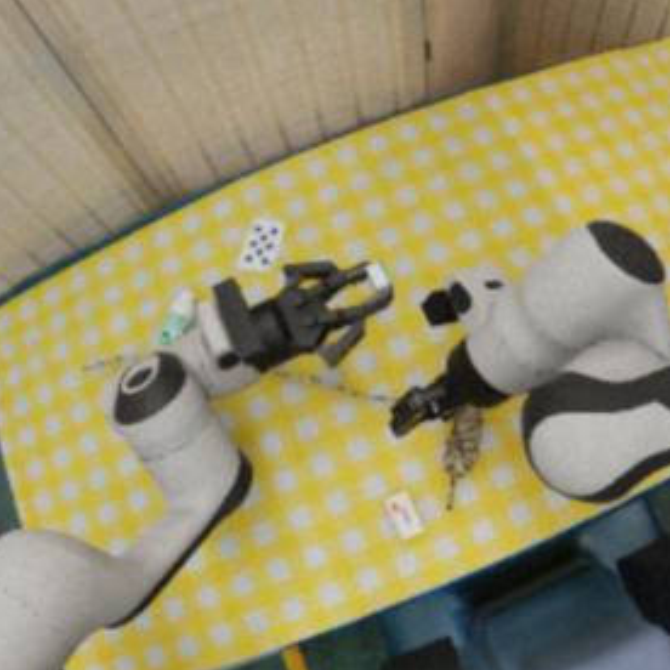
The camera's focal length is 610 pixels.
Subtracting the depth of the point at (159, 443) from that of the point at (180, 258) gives 0.383 metres.
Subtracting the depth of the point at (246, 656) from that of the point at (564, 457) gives -0.346 metres.
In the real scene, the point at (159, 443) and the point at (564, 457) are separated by 0.373 metres, point to point.
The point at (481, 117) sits 0.958 metres from the camera.
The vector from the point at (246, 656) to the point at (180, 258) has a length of 0.608 metres.
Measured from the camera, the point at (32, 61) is 0.719 metres away.
